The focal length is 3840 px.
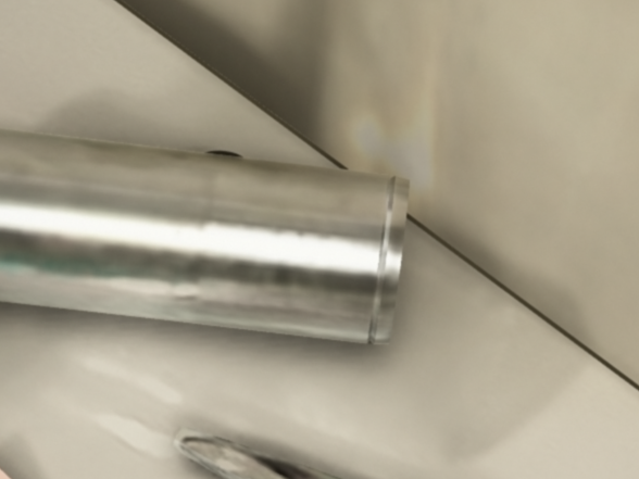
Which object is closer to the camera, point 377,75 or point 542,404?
point 542,404

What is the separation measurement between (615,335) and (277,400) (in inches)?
1.90

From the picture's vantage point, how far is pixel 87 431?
0.52 metres

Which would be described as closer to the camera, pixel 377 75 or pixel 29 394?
pixel 29 394

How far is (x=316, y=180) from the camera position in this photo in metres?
0.52

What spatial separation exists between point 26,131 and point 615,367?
0.09 m

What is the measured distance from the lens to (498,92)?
1.726 feet

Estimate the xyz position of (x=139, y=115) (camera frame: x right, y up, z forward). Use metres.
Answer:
(-0.026, 0.018, 0.556)

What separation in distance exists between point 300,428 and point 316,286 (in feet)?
0.07

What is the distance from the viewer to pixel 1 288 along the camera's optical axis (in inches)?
20.53

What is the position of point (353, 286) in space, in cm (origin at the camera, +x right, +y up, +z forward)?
(0.5, -0.6, 51.9)

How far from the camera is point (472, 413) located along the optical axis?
527mm

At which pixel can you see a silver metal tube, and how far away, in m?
[234,217], 0.518 m

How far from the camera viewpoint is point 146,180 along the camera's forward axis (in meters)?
0.52

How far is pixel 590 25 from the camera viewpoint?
50.1 cm

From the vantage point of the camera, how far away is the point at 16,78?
0.56m

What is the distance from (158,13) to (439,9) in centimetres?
7.0

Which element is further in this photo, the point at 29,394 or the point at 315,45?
the point at 315,45
